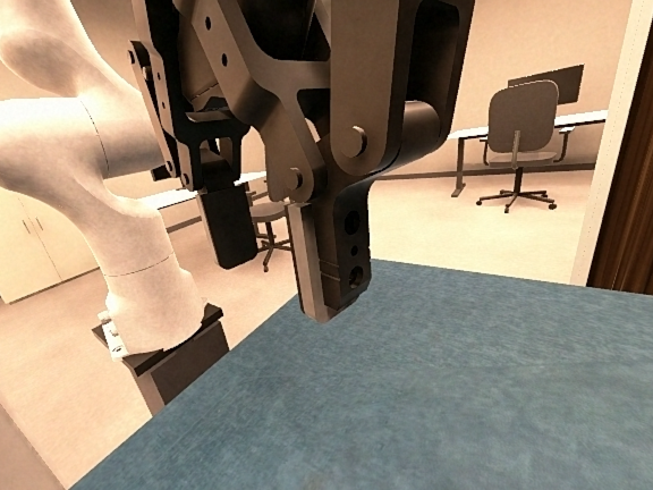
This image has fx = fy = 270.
Along the camera's viewing axis, point (605, 297) is 0.472 meters out.
Point (324, 379) is at a depth of 0.359 meters.
The estimated distance from point (605, 297) to point (252, 335) is 0.543 meters.
Comparing how far point (560, 365) and point (252, 335) are from the camera, the farther is point (252, 335).
